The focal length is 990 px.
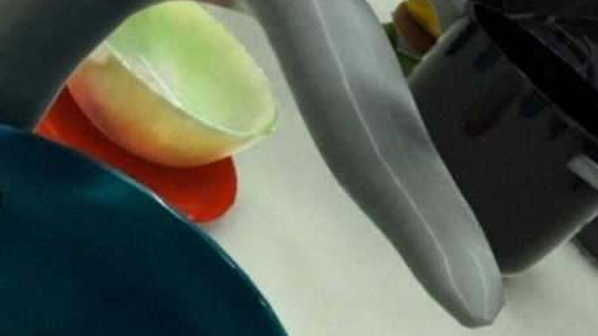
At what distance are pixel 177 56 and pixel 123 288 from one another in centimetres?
17.2

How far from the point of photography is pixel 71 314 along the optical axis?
0.219m

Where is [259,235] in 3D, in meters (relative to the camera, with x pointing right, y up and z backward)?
(-0.014, -0.024, -0.354)

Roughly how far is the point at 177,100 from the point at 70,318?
0.513 feet

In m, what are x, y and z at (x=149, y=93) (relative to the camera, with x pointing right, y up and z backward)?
(-0.044, 0.022, -0.294)

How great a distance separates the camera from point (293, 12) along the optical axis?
123 mm

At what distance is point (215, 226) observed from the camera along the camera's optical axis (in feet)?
1.108

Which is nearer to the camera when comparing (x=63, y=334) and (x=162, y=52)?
(x=63, y=334)

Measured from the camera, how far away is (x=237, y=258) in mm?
333

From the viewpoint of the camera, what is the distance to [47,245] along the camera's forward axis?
8.14 inches

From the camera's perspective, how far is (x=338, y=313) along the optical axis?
0.352 m

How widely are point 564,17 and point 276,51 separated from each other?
87.0cm

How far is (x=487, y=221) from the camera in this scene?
445 mm

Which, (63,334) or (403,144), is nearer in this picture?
(403,144)

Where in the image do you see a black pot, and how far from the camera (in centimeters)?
(490, 115), 43.1 centimeters

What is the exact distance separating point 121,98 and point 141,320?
10.4cm

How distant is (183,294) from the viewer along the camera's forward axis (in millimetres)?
196
